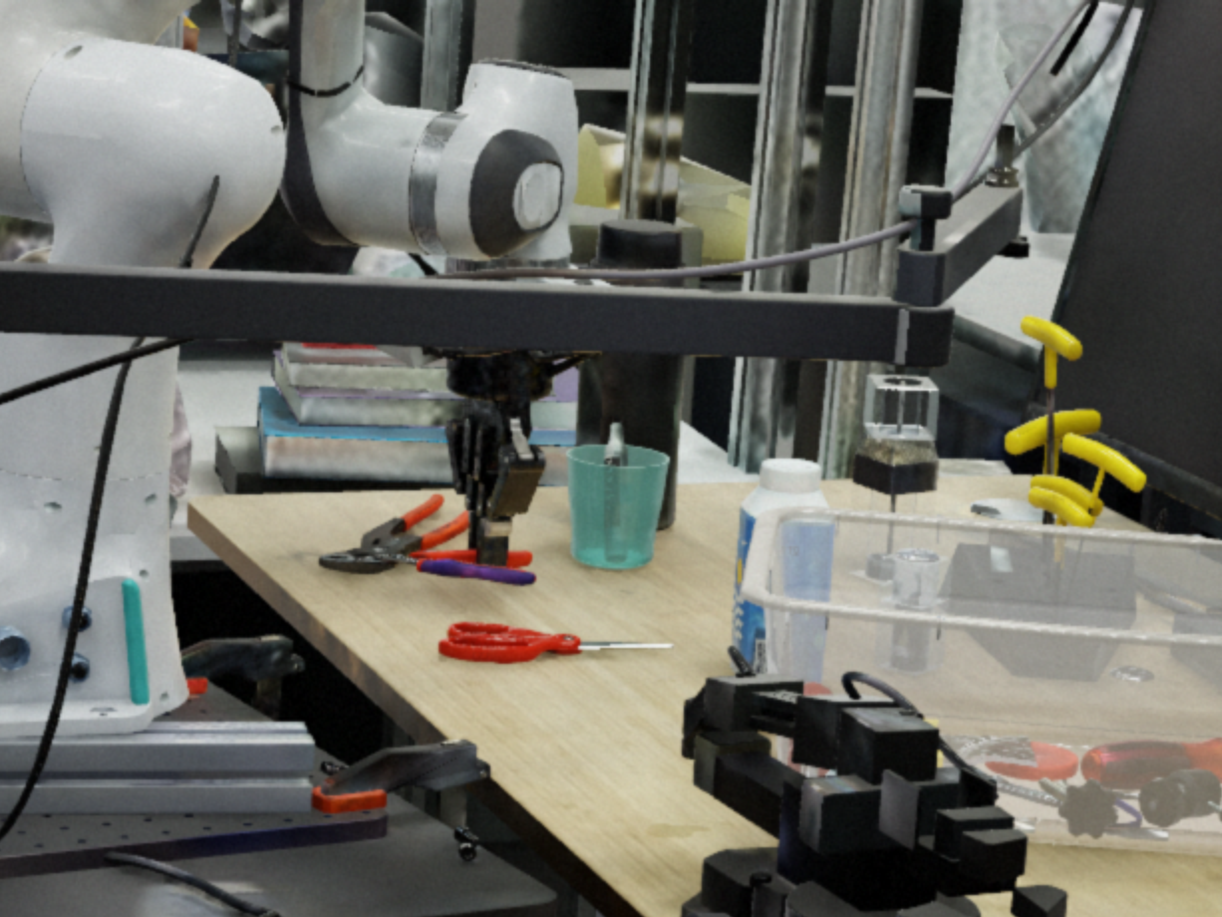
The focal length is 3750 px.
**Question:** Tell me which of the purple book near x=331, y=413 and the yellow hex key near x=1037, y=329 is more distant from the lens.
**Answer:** purple book

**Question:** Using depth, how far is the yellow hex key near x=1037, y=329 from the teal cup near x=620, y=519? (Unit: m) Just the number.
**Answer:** 0.35

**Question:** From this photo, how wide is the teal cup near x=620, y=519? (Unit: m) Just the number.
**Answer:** 0.07

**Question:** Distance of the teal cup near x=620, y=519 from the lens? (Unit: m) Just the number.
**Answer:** 2.77

